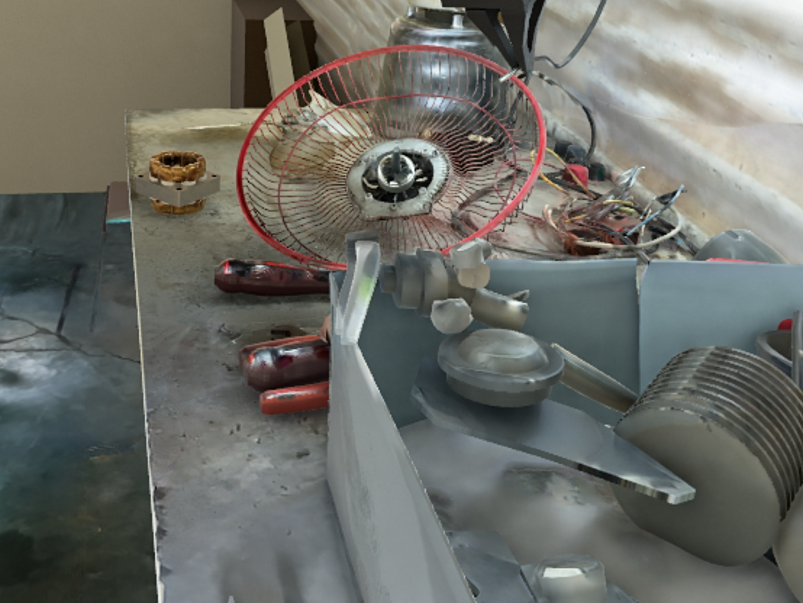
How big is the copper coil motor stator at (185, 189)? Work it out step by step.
Actual size ≈ 7.1 cm
Endpoints: (152, 156), (204, 208)
Size in the image = sqrt((204 - 152)^2 + (208 - 156)^2) = 74 px
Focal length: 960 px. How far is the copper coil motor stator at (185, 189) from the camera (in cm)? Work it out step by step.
Depth = focal length * actual size / size in the image = 960 * 7.1 / 74 = 92.1 cm
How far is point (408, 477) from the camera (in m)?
0.39
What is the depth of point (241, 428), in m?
0.62
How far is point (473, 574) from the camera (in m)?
0.43
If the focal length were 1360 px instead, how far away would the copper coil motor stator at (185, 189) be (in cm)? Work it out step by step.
Depth = focal length * actual size / size in the image = 1360 * 7.1 / 74 = 130.5 cm
